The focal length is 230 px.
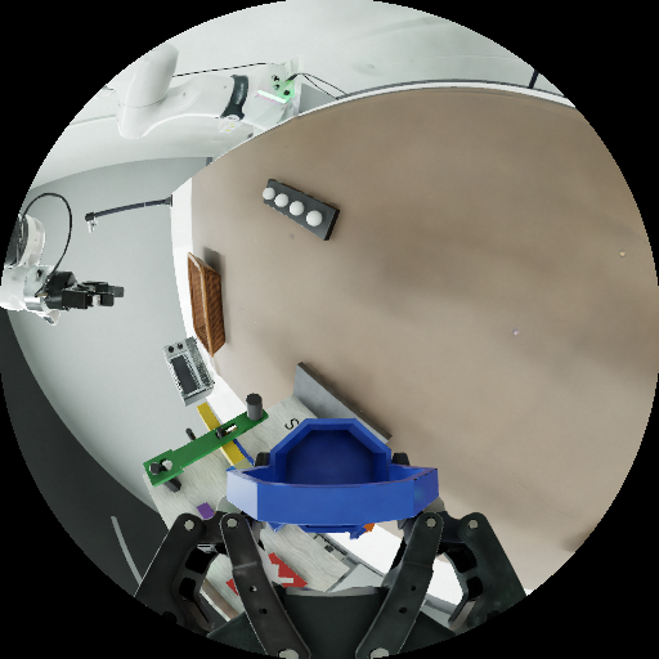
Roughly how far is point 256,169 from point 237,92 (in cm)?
22.9

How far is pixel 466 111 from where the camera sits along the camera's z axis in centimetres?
11.5

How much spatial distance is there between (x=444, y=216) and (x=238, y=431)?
1.168 ft

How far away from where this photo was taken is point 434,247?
0.196m

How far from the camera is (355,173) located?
0.727ft

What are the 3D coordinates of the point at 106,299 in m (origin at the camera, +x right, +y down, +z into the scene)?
(-0.370, -0.050, 0.248)

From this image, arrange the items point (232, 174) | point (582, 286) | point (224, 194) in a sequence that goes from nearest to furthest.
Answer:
point (582, 286) → point (232, 174) → point (224, 194)

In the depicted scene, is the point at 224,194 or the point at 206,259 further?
the point at 206,259

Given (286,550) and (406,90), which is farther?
(286,550)

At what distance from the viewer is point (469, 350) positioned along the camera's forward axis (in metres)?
0.202

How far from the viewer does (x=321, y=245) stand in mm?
294

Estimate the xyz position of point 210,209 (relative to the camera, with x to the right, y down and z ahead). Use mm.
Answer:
(-329, -332, 512)

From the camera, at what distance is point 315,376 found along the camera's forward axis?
0.380 meters

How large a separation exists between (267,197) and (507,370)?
38.8cm

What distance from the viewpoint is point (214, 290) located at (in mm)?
547

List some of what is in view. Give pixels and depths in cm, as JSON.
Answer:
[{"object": "slide", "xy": [214, 424], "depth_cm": 29.5}, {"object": "brown basket", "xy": [207, 281], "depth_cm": 51.8}, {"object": "lever", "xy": [183, 452], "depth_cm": 22.8}, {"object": "blue octagonal container", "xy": [340, 494], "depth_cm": 4.2}, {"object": "black tray", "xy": [279, 188], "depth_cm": 29.7}, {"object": "oven", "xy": [196, 372], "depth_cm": 98.0}]

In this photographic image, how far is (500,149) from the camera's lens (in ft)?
0.377

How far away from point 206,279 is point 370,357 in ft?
1.493
